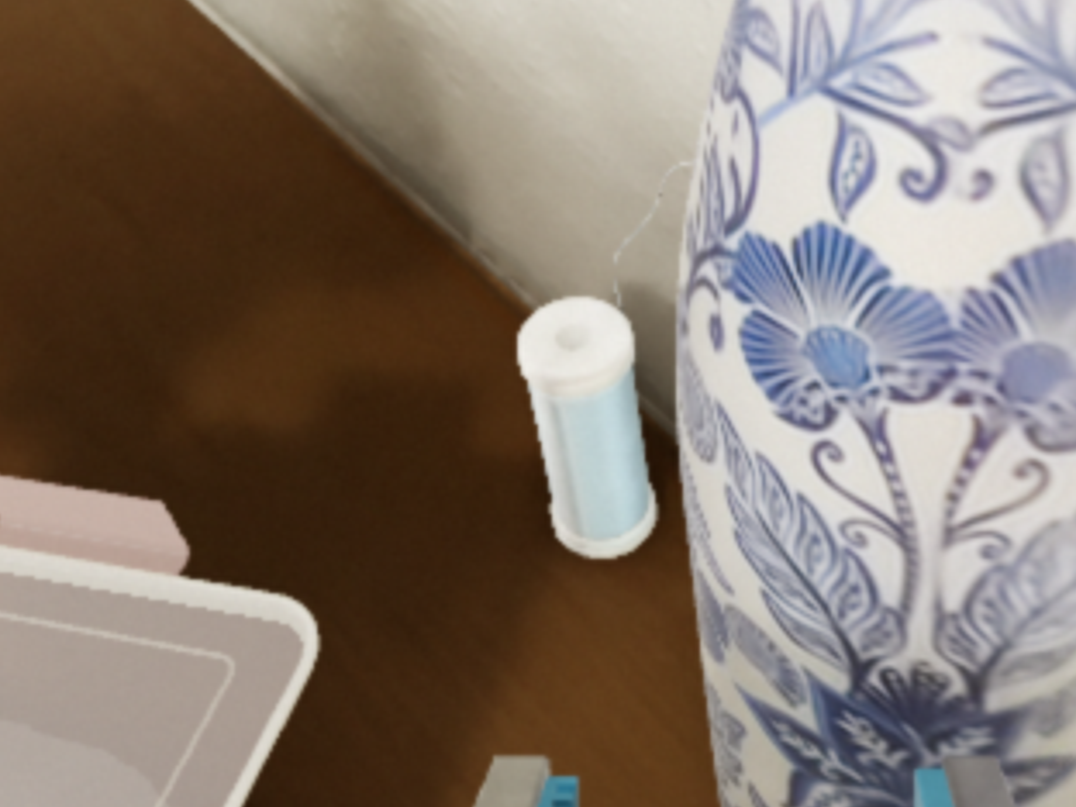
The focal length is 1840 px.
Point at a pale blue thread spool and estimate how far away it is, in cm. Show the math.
Location: (581, 415)
Edges: (542, 437), (637, 418)
Size in pixels = √((637 - 542)² + (437 - 418)²) = 97 px
Real size ≈ 2.0 cm
Distance = focal length · real size / size in pixels = 1840 · 2.0 / 97 = 37.9 cm
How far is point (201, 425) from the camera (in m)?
0.436
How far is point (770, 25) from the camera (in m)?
0.190
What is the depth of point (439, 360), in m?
0.447
